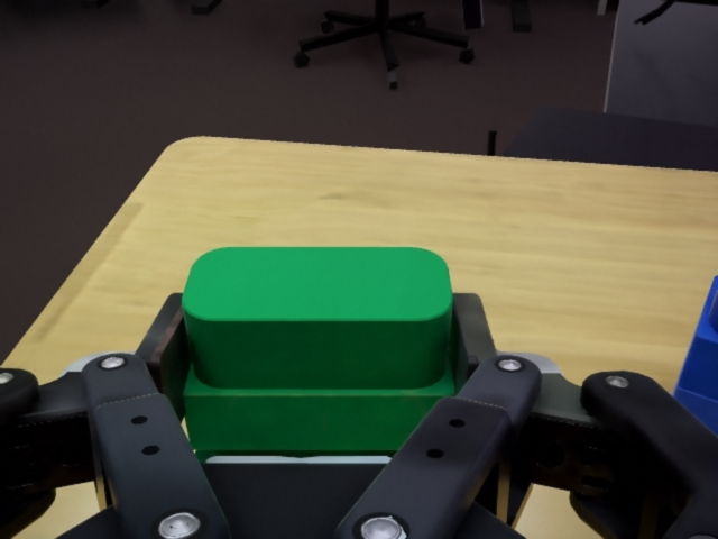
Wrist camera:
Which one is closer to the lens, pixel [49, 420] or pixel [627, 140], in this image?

pixel [49, 420]

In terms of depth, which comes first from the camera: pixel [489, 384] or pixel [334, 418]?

Pixel [489, 384], I think.

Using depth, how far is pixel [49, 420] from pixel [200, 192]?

Roughly 0.239 meters.

